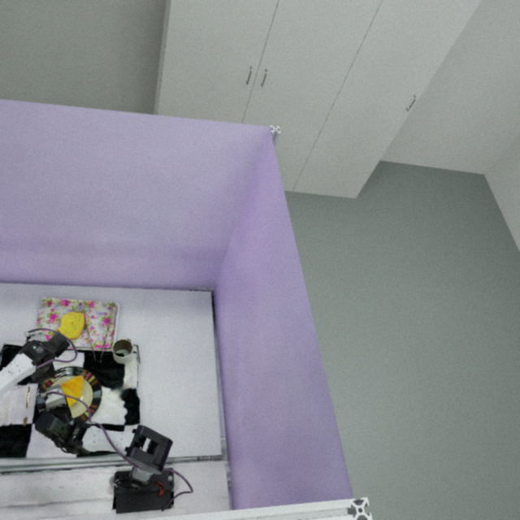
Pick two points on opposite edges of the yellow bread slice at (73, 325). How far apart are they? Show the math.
Physical size ≈ 9.1 cm
Edges: (60, 320), (82, 329)
Size in pixels = √((82 - 60)² + (329 - 320)²) = 24 px
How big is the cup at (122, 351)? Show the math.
Physical size ≈ 9.2 cm
Edges: (122, 339), (122, 363)
Size in pixels = 363 - 339 = 24 px
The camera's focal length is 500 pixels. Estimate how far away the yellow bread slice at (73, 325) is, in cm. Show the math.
Distance from the camera = focal length × physical size / size in pixels = 500 × 9.1 / 24 = 189.6 cm
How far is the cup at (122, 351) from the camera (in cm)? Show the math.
Distance from the camera = focal length × physical size / size in pixels = 500 × 9.2 / 24 = 191.7 cm
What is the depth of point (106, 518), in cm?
163.7
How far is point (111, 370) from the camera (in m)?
1.910
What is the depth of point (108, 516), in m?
1.643
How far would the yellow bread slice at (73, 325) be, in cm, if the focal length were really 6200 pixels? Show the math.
Distance from the camera = focal length × physical size / size in pixels = 6200 × 9.1 / 24 = 2350.8 cm
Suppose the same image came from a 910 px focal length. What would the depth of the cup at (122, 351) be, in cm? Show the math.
Distance from the camera = focal length × physical size / size in pixels = 910 × 9.2 / 24 = 348.8 cm
